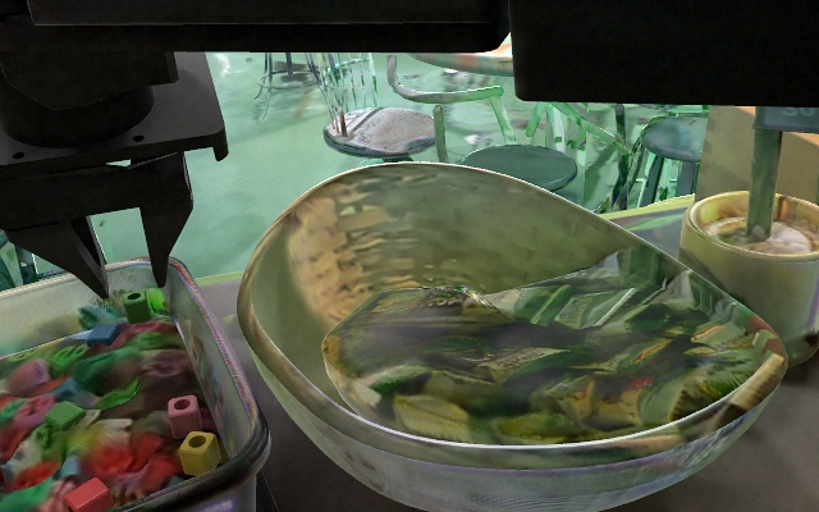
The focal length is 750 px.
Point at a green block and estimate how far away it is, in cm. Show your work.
Pixel: (135, 314)
Endpoints: (132, 292), (140, 322)
Size in the image = sqrt((140 - 132)**2 + (322 - 292)**2) = 31 px
Actual size ~ 1.5 cm
Depth = focal length * actual size / size in the image = 750 * 1.5 / 31 = 36.3 cm
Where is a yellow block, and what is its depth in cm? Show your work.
Pixel: (200, 458)
Endpoints: (180, 457), (218, 447)
Size in the image = sqrt((218 - 180)**2 + (457 - 447)**2) = 39 px
Actual size ~ 1.3 cm
Depth = focal length * actual size / size in the image = 750 * 1.3 / 39 = 25.0 cm
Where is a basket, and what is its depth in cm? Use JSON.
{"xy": [408, 233], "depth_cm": 43.2}
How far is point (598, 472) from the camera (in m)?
0.238
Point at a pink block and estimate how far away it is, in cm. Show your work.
Pixel: (186, 420)
Endpoints: (169, 420), (199, 413)
Size in the image = sqrt((199 - 169)**2 + (420 - 413)**2) = 31 px
Actual size ~ 1.1 cm
Depth = focal length * actual size / size in the image = 750 * 1.1 / 31 = 26.6 cm
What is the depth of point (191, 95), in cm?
29.2
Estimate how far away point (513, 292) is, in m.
0.356
